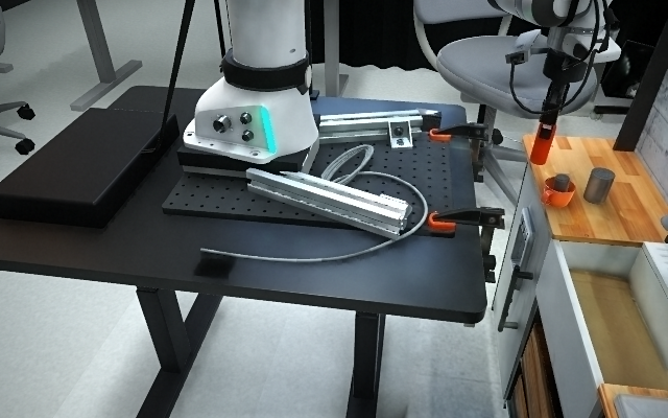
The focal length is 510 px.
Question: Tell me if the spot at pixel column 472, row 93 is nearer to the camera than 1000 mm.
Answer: No

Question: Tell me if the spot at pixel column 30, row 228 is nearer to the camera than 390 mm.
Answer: No

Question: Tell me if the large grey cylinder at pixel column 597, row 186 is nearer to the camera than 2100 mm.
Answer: Yes

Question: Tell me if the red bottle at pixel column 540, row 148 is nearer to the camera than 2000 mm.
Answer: Yes

